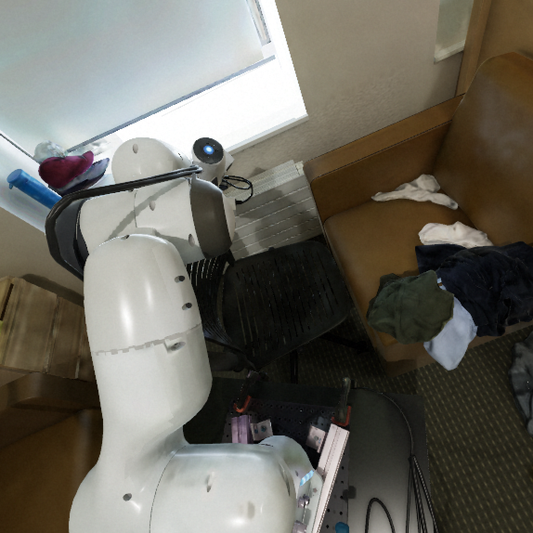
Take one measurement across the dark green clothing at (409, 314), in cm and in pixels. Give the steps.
Physical size: about 17.5 cm
Edge pixels: (407, 276), (412, 343)
Size in pixels = sqrt((412 - 407)^2 + (343 - 276)^2) = 67 px
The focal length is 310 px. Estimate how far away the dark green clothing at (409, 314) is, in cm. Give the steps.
Distance = focal length * physical size / size in pixels = 310 * 17.5 / 67 = 81.0 cm
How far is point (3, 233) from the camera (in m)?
1.287
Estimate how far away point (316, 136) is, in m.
1.336
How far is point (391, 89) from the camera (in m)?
1.259
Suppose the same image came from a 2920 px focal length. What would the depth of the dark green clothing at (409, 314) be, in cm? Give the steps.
Distance = focal length * physical size / size in pixels = 2920 * 17.5 / 67 = 762.7 cm
